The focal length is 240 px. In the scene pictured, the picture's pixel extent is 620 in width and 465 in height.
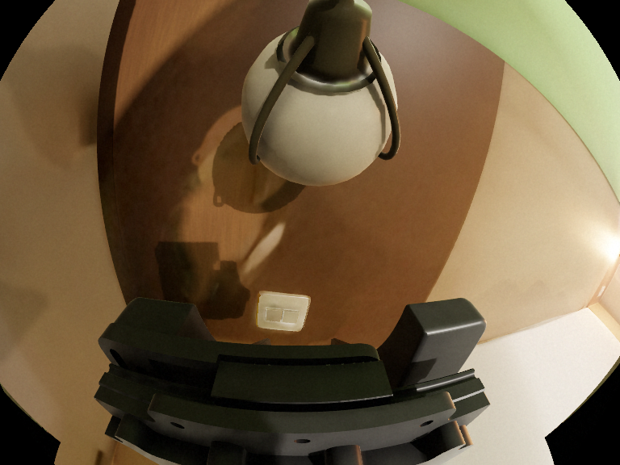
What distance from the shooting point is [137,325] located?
0.129 feet

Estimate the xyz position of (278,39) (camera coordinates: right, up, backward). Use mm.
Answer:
(-18, 107, -101)

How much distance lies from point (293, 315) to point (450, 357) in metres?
0.35

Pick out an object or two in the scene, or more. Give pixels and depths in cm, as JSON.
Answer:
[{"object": "white wall lamp shade", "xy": [316, 110], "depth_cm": 10.3}, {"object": "wall switch plate", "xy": [298, 302], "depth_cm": 36.9}]

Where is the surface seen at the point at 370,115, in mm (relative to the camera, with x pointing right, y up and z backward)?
(31, 60, -109)

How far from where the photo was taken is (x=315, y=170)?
0.463ft

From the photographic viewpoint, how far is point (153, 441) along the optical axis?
2.6cm

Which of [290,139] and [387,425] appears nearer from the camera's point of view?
[387,425]

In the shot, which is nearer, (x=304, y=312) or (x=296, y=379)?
(x=296, y=379)

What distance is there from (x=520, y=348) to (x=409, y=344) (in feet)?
2.73

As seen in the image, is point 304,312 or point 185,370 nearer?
point 185,370

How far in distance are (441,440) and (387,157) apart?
0.15 meters

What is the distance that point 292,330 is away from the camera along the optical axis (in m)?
0.40

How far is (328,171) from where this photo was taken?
0.14 meters

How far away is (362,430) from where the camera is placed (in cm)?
2.5

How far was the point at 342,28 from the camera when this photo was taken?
6.6 cm

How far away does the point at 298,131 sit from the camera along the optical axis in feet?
0.37
